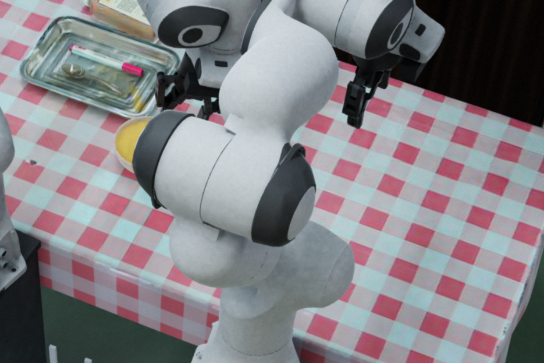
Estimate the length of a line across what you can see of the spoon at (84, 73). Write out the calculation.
True size ~ 11.3 cm
Opposite edges: (61, 65), (118, 86)
Apparent size = sqrt((118 - 61)**2 + (86 - 65)**2) = 61 px
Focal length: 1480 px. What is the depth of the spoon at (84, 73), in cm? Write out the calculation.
Distance = focal length * true size / apparent size = 1480 * 11.3 / 61 = 274.2 cm
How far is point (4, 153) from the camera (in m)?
2.07
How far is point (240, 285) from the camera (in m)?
1.83
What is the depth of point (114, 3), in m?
2.72
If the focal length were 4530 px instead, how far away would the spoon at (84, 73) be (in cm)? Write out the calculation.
Distance = focal length * true size / apparent size = 4530 * 11.3 / 61 = 839.2 cm
